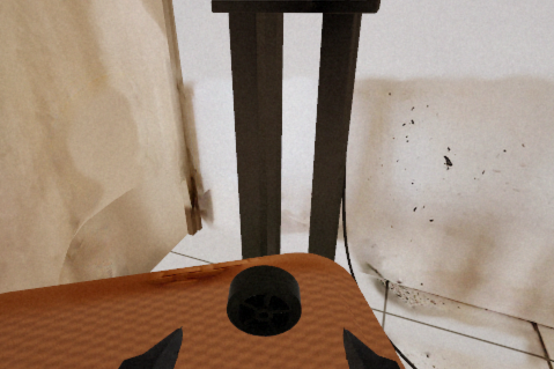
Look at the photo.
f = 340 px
pre-approach TCP alignment for the spot at pixel x=259, y=280 ... Left 0.2 cm / up 1.6 cm.
the small black wheel near x=266, y=315 lateral offset from the gripper axis ... Right 0.2 cm.
